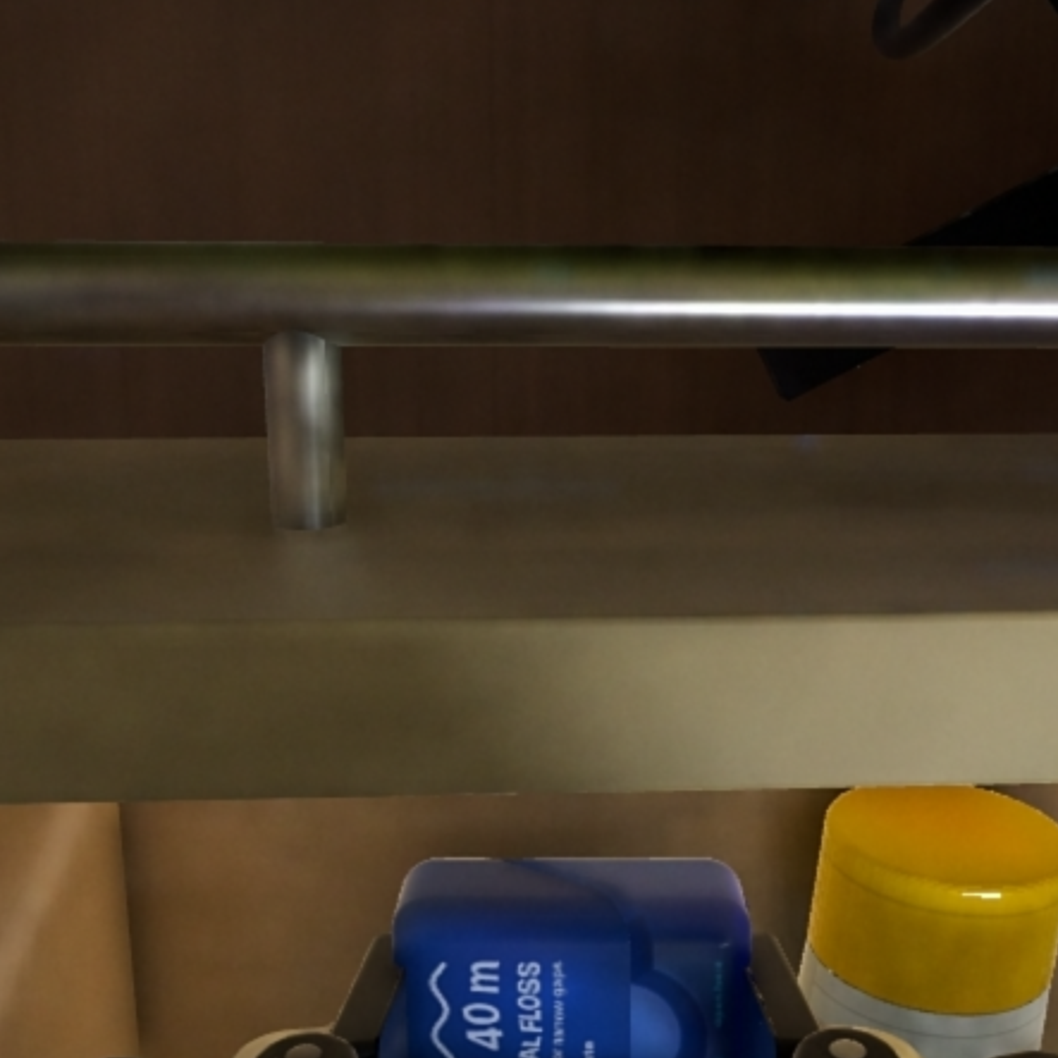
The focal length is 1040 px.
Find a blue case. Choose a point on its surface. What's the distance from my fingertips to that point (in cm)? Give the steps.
Where the fingertips would meet: at (575, 985), depth: about 16.4 cm
Blue case: at (607, 977), depth: about 14.5 cm
Ahead = object depth - fingertip depth = 14.5 - 16.4 = -1.9 cm
Right of the fingertips: about 0.5 cm
Down from the fingertips: about -1.0 cm
Straight-line distance = sqrt(ahead^2 + right^2 + down^2) = sqrt((-1.9)^2 + 0.5^2 + (-1.0)^2) = 2.2 cm
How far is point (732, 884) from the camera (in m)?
0.152
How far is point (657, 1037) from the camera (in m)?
0.148
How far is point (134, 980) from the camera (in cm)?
20.1
